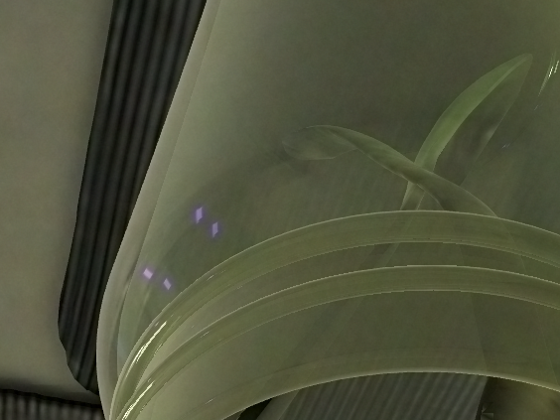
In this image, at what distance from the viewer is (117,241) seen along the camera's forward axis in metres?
0.239

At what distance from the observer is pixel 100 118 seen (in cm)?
22.0

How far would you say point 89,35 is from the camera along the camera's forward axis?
212mm

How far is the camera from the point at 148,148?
22.4cm

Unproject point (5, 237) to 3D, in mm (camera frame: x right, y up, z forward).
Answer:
(-67, -7, 244)

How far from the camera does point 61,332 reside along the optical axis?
256 millimetres

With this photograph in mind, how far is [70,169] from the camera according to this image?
0.760 feet

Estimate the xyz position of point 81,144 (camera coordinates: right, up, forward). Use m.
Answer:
(-0.045, 0.015, 0.228)

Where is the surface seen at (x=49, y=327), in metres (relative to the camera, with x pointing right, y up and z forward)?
(-0.060, -0.031, 0.260)

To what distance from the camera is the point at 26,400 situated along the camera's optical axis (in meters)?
0.271

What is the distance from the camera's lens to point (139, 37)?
20.8 centimetres

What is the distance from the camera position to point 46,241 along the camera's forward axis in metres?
0.244
